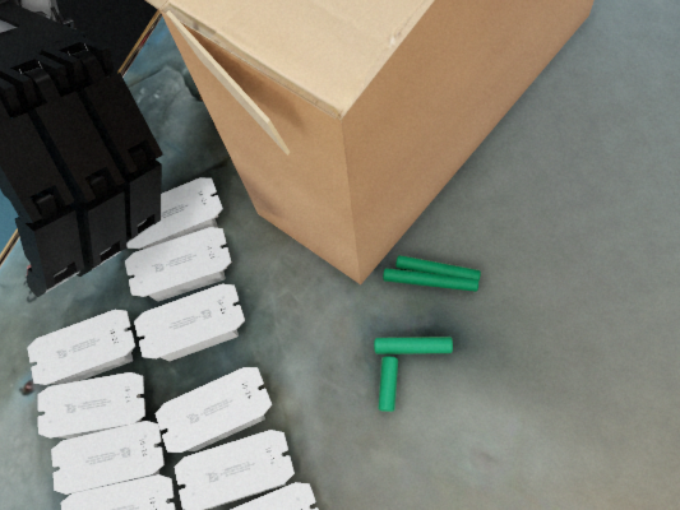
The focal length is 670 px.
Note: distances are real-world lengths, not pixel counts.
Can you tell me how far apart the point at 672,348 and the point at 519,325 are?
11.1cm

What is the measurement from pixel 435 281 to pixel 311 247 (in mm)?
103

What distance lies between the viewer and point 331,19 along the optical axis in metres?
0.306

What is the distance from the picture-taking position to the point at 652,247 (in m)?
0.525

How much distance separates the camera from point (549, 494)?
18.86 inches

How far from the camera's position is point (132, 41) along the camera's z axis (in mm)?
1055

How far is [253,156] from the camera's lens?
1.414ft

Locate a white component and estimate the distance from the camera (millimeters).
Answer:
[202,258], 543 millimeters

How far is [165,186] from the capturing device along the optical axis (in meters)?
0.594

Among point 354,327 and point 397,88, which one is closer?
point 397,88

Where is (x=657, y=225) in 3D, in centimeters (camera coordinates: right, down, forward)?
(25.0, -2.4, 53.0)

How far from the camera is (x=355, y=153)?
1.094 ft

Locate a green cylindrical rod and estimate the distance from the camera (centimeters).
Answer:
(436, 343), 50.9 centimeters

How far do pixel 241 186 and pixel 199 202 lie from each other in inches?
1.71

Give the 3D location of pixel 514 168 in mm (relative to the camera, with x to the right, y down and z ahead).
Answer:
(145, -71, 560)

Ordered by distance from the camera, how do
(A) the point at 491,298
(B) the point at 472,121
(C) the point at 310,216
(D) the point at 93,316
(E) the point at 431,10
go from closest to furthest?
(E) the point at 431,10
(C) the point at 310,216
(B) the point at 472,121
(A) the point at 491,298
(D) the point at 93,316

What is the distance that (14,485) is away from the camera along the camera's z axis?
0.527 meters

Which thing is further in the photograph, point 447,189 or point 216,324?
point 447,189

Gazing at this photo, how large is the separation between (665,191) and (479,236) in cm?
15.2
